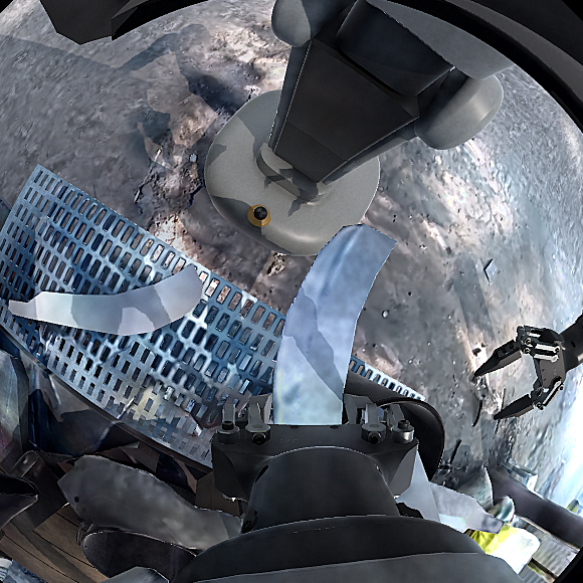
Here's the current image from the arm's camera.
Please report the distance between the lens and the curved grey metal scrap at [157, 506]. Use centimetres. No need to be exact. Maybe 26 cm.
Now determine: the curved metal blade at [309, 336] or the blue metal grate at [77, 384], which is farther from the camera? That would be the blue metal grate.
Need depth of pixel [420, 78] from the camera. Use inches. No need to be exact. 8 in from the camera.
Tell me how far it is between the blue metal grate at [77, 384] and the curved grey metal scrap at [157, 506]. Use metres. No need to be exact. Looks like 0.23 m.
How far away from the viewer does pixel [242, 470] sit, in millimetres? The camera is 90 mm from pixel [242, 470].
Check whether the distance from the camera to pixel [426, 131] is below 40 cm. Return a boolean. true
